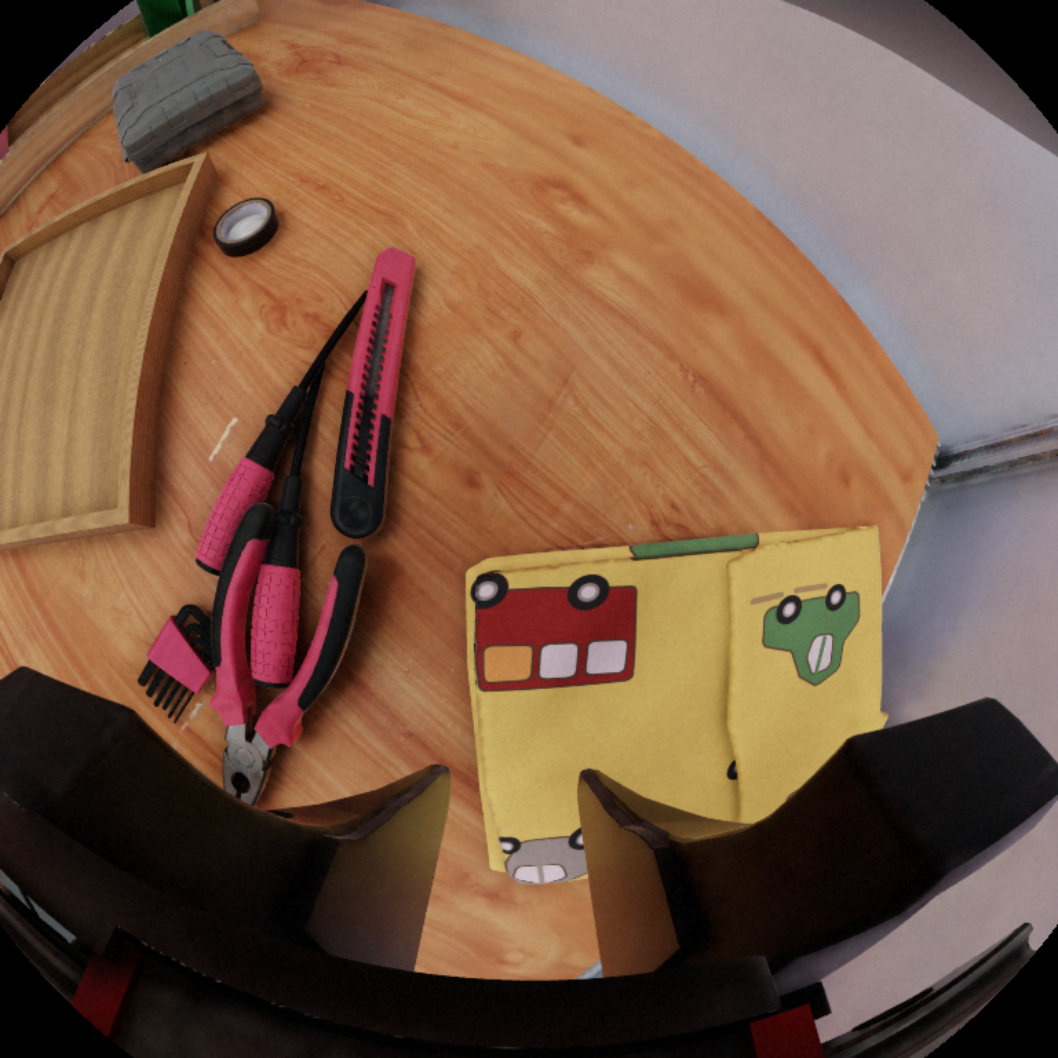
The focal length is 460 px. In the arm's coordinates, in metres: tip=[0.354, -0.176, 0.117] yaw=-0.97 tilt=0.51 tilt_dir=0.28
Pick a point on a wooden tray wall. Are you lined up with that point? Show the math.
Wooden tray wall: pixel (160, 294)
Going straight down, the gripper lands at: (486, 689)
Offset right in the image ≈ -0.194 m
Offset up in the image ≈ 0.202 m
Image right, in the arm's axes = (cos(yaw), sin(yaw)) = (cos(-0.97), sin(-0.97)) = (0.565, -0.825)
Image up, in the arm's axes = (-sin(yaw), cos(yaw)) = (0.825, 0.565)
Move = offset right × image right + offset up × image up = -0.194 × (0.565, -0.825) + 0.202 × (0.825, 0.565) = (0.057, 0.274) m
New position = tip + move = (0.354, -0.176) + (0.057, 0.274) = (0.411, 0.098) m
Length of the move = √(0.057² + 0.274²) = 0.280 m
Lined up (within 0.02 m)? 0.280 ≥ 0.02, so no
